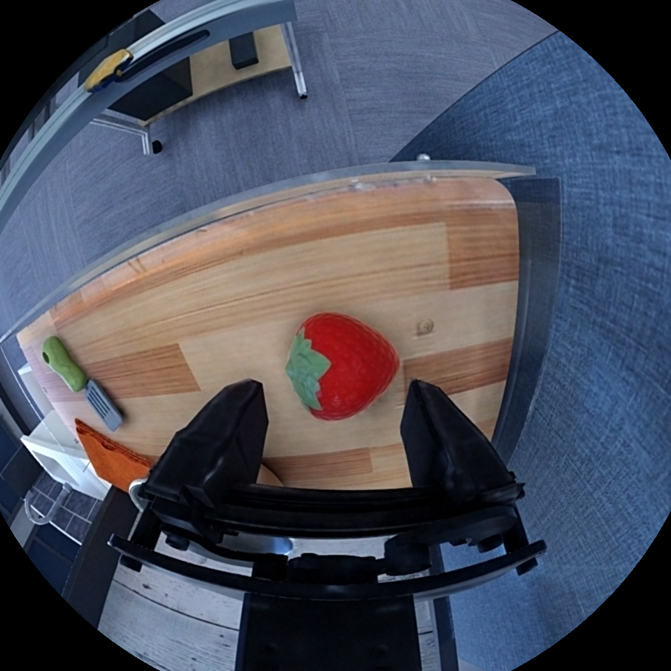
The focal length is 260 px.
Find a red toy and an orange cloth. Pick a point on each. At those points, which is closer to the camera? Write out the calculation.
Red toy: at (330, 348), depth ≈ 8.1 cm
Orange cloth: at (102, 453), depth ≈ 16.1 cm
Depths: 8.1 < 16.1
Closer: red toy
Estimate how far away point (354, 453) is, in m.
0.154
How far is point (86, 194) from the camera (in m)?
0.523
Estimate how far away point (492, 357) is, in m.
0.124
